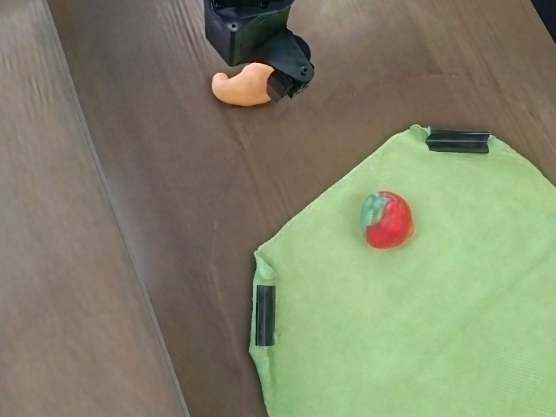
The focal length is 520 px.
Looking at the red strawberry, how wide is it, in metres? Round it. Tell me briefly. The red strawberry: about 0.04 m.
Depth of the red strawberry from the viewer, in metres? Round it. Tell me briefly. Looks like 0.38 m.
